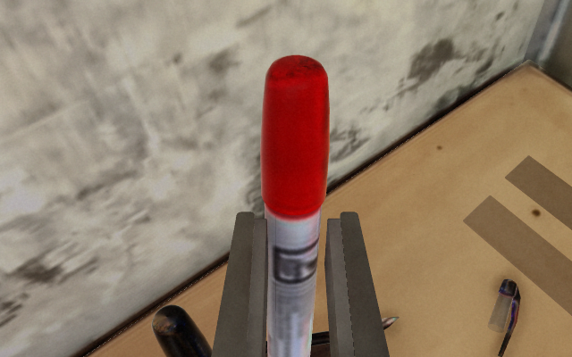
Which way is the pen cap seen at (494, 322) from the fingertips, left or right, and how far, in millimeters?
right 116 millimetres
Is the gap between the fingertips and the translucent strip seen at (508, 236) smaller than 600 millimetres? Reply YES or NO.
YES
How deep is the pen cap seen at (494, 322) relative to the fingertips, in the gripper's pointing direction, in millimeters?
88 millimetres
